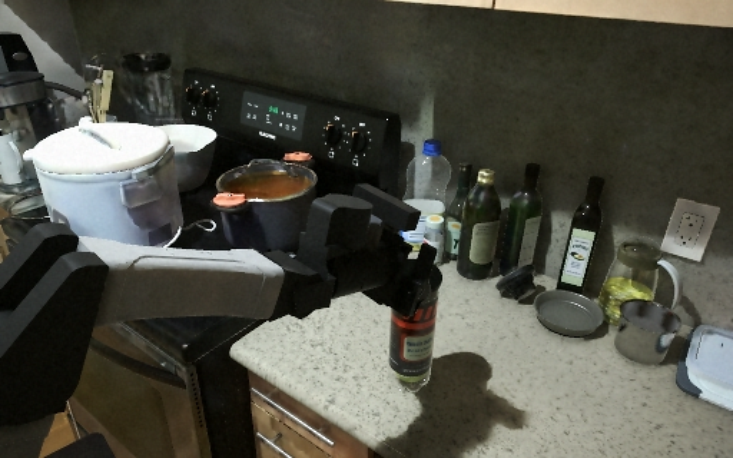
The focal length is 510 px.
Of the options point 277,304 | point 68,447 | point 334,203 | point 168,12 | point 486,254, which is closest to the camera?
point 277,304

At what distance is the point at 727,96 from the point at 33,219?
1501 mm

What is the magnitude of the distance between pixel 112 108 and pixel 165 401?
5.058 ft

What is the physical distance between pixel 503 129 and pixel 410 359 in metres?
0.571

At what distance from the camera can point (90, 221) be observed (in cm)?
103.0

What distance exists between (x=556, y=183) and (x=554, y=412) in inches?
19.07

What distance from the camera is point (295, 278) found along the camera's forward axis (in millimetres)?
526

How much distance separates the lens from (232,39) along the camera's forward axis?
5.046ft

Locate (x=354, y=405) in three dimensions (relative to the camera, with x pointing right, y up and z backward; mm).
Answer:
(-20, -289, -838)

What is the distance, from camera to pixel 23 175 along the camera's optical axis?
1.530 meters

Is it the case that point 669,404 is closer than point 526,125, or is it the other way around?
point 669,404

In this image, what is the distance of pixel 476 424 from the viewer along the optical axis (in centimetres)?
80.9

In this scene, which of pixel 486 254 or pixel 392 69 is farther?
pixel 392 69

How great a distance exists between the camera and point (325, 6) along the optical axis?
1289 mm

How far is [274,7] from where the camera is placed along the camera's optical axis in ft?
4.572

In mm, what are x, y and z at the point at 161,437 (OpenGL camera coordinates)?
(-446, -452, -1112)

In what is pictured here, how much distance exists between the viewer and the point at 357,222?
57.2cm
